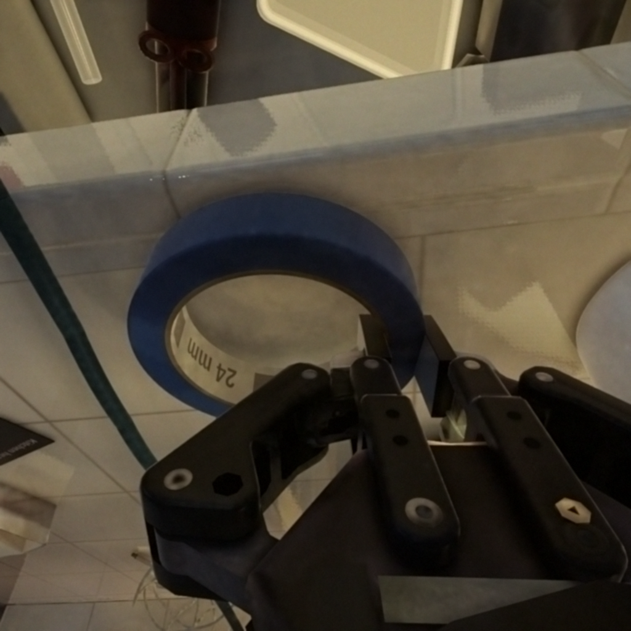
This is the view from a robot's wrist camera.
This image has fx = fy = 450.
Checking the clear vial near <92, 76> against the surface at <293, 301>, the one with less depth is the surface at <293, 301>.
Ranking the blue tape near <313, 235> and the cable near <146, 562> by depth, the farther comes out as the cable.
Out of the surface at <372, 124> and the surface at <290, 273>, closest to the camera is the surface at <290, 273>.
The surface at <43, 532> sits 354 millimeters from the camera.
